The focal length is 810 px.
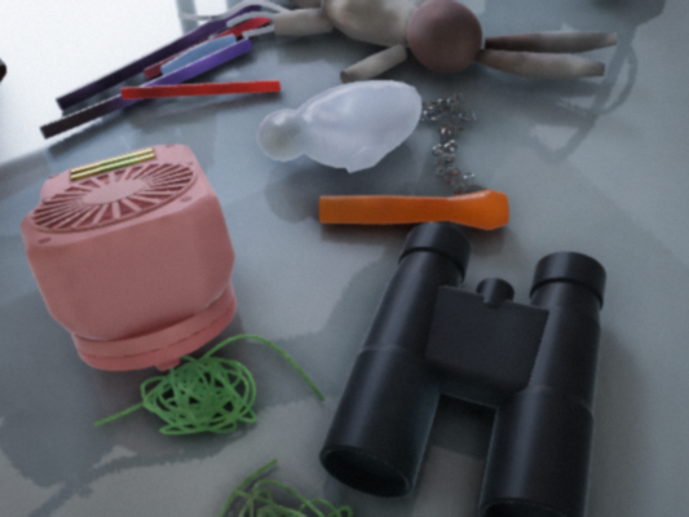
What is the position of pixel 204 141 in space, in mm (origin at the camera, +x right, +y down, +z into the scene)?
(-78, -65, 453)

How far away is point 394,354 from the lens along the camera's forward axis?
1.050 feet

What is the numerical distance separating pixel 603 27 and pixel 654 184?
0.448 ft

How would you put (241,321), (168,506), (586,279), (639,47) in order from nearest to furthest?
(168,506)
(586,279)
(241,321)
(639,47)

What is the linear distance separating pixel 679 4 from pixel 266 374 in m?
0.371

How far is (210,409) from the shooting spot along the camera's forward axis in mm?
336

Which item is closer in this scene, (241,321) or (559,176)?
(241,321)

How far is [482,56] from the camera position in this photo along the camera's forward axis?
1.530 feet

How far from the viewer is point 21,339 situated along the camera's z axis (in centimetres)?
37.4

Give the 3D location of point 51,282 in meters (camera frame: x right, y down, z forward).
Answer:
(-0.109, 0.009, 0.302)

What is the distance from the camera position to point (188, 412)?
13.09 inches

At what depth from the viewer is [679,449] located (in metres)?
0.332

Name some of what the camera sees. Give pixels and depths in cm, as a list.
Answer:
- dark stick (182,40): 49.6 cm
- green string (189,376): 34.6 cm
- orange stick (396,208): 39.9 cm
- rabbit doll (454,35): 45.6 cm
- pink toy (128,253): 30.2 cm
- red stick (164,91): 46.3 cm

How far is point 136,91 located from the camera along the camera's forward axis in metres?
0.460

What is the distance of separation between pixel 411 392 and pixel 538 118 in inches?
8.45

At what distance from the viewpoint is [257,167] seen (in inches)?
17.30

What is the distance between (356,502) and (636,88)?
29.9 centimetres

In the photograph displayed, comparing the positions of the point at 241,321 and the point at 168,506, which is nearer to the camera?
the point at 168,506
